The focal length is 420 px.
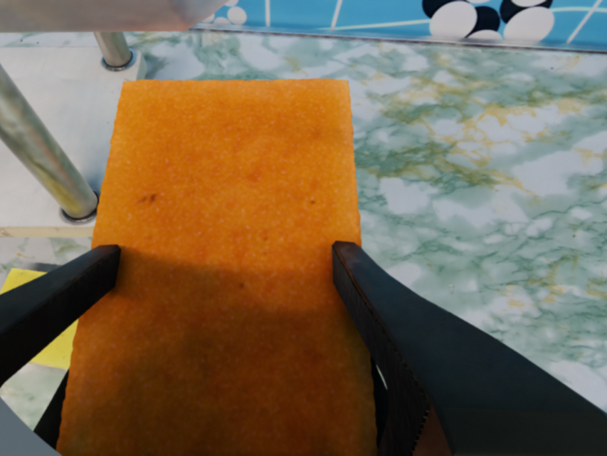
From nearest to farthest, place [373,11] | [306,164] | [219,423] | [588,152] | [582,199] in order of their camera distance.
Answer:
[219,423], [306,164], [582,199], [588,152], [373,11]

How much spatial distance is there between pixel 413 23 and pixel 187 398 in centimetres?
56.2

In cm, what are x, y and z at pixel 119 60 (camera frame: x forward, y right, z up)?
(37.5, -16.6, 15.2)

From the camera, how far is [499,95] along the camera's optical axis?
0.48 meters

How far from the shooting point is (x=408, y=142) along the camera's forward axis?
440 mm

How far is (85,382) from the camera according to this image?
91 mm

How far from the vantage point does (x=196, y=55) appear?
489 mm

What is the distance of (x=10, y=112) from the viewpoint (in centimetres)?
21.4

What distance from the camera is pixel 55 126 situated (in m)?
0.35

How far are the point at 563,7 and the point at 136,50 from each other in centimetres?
48.7

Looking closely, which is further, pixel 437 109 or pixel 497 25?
pixel 497 25

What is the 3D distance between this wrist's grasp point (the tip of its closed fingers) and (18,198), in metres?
0.28

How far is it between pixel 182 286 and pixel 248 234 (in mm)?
21

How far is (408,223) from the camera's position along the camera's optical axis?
394 millimetres

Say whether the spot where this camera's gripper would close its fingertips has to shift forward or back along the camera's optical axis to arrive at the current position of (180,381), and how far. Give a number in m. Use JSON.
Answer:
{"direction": "back", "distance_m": 0.025}

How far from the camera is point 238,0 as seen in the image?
523 millimetres

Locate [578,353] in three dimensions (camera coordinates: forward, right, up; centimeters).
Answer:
(34.6, 21.5, -9.8)

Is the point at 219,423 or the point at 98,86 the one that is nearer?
the point at 219,423

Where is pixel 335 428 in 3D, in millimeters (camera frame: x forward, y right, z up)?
(91, 7, -43)

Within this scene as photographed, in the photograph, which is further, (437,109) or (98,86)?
(437,109)

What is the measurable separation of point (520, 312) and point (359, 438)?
1.039 ft

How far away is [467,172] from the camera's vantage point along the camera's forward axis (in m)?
0.42

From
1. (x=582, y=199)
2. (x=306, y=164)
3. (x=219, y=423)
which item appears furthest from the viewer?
(x=582, y=199)

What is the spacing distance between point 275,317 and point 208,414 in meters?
0.03

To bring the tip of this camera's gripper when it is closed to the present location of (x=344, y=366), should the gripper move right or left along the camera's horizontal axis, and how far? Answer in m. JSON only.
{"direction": "right", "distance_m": 0.029}

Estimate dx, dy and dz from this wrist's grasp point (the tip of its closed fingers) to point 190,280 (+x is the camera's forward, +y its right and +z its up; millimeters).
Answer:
(-17, -7, -6)

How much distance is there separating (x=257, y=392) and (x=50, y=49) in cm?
42.9
